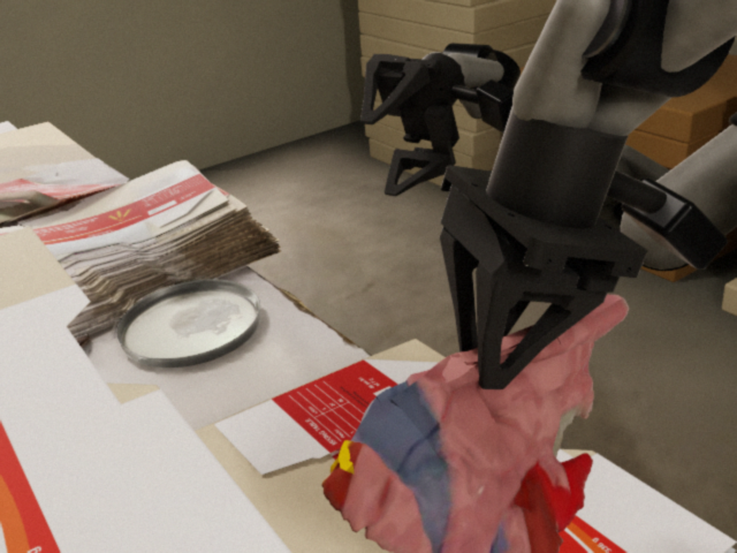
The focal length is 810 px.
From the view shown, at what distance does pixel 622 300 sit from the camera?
45.8 centimetres

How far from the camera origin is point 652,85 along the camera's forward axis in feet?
1.13

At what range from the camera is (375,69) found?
2.648 ft

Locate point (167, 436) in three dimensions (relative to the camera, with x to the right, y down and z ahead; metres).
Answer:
(-0.075, 0.060, 0.304)

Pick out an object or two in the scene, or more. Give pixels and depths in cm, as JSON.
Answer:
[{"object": "round shallow container", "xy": [172, 333], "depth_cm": 82.8}, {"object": "carton", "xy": [242, 244], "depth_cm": 94.0}]

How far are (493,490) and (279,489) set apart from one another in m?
0.20

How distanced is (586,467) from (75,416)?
30.0 cm

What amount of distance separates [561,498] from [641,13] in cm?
26.6

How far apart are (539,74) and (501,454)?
7.84 inches

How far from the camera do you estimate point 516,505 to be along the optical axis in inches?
16.90

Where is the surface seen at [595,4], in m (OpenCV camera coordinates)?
(0.091, -0.109, 0.323)

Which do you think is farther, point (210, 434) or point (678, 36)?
point (210, 434)

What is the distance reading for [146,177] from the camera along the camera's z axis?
1.13 m

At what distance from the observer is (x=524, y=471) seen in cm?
44.5

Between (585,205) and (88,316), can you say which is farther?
(88,316)

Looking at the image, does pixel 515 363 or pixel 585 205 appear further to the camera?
pixel 515 363

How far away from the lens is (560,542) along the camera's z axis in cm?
44.3

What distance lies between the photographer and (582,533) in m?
0.51
